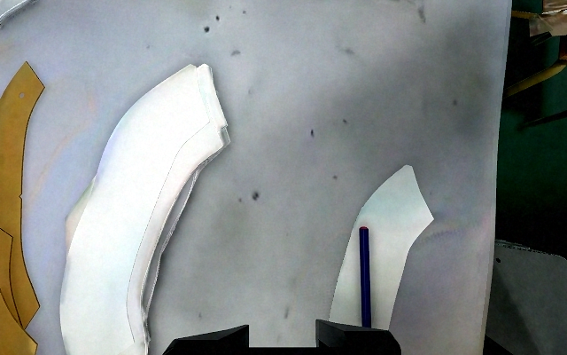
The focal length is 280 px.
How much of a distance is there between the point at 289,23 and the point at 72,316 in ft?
0.977

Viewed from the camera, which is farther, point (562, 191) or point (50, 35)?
point (562, 191)

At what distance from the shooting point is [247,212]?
0.768 feet

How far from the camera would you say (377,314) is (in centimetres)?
22.8

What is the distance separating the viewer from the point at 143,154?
0.729ft

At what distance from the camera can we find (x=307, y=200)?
0.235 meters

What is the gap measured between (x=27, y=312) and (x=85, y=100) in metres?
0.183

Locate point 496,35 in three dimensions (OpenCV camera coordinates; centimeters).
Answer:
(18.6, -12.3, 24.1)

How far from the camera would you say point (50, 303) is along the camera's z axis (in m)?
0.231

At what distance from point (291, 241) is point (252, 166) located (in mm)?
72

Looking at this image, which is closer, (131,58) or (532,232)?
(131,58)

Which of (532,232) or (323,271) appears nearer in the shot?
(323,271)

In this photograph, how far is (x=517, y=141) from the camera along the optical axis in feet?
3.405

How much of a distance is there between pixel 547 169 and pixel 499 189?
7.80 inches

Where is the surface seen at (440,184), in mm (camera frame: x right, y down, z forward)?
(134, 6, 235)

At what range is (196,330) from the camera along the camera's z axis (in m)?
0.230

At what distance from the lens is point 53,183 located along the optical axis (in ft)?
0.772
